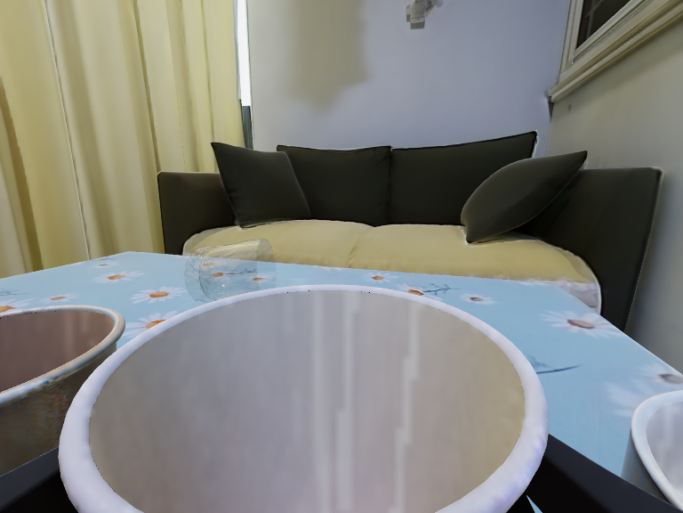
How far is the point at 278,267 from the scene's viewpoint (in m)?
0.533

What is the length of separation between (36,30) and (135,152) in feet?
1.247

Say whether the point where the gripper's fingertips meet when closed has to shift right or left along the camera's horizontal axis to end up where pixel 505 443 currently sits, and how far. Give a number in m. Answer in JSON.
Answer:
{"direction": "right", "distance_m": 0.032}

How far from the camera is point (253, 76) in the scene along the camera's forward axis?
1.553 m

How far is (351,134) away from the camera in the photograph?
1.486 meters

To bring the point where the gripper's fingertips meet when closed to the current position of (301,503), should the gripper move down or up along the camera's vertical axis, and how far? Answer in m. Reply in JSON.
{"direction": "down", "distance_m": 0.045}

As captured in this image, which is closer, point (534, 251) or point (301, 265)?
point (301, 265)

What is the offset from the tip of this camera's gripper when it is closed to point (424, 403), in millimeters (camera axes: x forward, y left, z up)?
(6, -28, -2)

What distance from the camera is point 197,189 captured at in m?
1.059

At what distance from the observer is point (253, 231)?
1061 mm

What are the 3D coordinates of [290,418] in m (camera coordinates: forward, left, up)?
(0.098, 0.017, -0.053)

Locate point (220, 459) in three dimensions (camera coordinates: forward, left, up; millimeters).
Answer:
(83, 33, -56)

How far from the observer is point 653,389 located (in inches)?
8.36

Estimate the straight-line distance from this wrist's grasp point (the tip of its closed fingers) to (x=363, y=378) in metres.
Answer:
0.022

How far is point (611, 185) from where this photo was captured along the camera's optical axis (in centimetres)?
68.2

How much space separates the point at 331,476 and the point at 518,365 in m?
0.084

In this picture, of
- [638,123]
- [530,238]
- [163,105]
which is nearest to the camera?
[638,123]

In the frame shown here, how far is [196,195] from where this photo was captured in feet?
3.427

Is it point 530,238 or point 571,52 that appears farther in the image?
point 571,52

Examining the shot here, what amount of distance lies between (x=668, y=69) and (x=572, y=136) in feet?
1.418

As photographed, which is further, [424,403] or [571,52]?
[571,52]

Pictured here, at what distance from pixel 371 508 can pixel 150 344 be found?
0.090 metres

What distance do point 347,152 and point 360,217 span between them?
0.995 feet

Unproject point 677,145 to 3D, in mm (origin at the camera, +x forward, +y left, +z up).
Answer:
(613, -686, 226)

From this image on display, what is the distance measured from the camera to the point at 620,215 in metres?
0.658

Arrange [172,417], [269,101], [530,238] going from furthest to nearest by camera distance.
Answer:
1. [269,101]
2. [530,238]
3. [172,417]

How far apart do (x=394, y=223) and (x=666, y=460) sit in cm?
121.8
